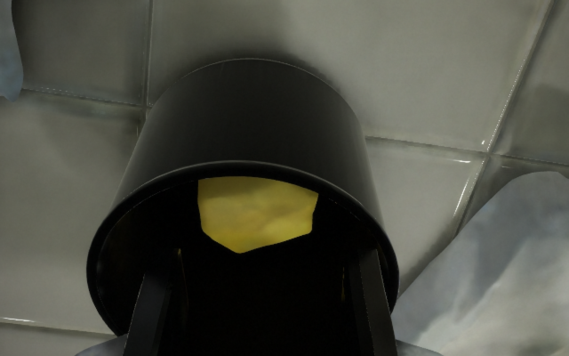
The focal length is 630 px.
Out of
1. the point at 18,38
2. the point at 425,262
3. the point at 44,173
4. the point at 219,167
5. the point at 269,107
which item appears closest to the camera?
the point at 219,167

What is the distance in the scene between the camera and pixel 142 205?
19.1 cm

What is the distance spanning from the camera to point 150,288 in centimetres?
13.1

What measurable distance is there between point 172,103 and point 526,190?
0.375 feet

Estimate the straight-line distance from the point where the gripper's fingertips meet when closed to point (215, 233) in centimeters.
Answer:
3.4

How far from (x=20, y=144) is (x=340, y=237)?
10.8 centimetres

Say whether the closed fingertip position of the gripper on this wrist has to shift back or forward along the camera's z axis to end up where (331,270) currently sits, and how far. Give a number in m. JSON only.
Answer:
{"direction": "forward", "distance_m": 0.045}

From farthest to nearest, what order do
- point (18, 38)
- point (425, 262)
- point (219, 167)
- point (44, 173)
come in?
point (425, 262)
point (44, 173)
point (18, 38)
point (219, 167)

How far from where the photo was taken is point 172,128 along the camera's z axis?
0.155m

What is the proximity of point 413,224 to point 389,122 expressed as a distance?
4.4cm

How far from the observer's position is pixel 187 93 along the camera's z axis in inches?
6.69

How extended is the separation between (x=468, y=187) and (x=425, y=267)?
0.038 metres

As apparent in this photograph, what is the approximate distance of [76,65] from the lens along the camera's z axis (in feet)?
0.614

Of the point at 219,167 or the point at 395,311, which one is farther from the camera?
the point at 395,311

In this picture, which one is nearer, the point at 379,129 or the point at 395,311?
the point at 379,129

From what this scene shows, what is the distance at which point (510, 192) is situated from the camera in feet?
0.670

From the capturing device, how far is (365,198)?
0.148 metres

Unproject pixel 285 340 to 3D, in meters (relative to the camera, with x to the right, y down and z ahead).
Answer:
(0.000, 0.048, 0.183)

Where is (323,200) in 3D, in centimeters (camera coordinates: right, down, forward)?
(1.3, 0.8, 21.3)

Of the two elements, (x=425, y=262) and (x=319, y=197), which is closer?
(x=319, y=197)

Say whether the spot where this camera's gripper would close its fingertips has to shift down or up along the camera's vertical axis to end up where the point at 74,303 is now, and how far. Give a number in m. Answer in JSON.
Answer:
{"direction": "down", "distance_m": 0.027}

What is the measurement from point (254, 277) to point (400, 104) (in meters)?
0.072

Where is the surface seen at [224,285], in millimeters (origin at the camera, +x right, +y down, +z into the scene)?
(-19, 34, 200)

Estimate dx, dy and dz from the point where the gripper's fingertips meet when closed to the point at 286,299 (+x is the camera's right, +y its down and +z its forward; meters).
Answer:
(0.006, 0.015, 0.046)

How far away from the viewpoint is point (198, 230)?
214mm

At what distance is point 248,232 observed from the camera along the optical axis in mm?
177
